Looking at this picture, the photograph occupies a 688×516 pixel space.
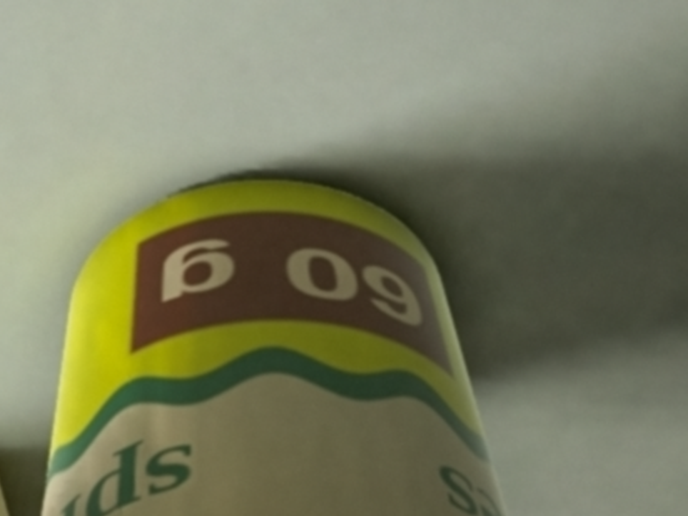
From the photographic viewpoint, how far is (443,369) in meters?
0.129

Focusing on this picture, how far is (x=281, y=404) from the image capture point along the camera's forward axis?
11.6 centimetres

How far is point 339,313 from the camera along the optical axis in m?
0.125

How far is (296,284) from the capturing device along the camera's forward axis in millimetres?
126

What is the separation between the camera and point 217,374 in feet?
0.389

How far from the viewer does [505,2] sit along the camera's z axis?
126 mm

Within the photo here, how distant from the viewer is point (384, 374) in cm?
12.2

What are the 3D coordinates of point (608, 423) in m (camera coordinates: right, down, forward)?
(0.029, 0.018, 0.169)

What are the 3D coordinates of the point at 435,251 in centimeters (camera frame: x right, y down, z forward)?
(0.9, -0.1, 14.7)

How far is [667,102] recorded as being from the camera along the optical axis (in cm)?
13.6

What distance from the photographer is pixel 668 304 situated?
0.156 metres

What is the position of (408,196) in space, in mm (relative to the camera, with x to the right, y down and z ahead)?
(6, -6, 141)
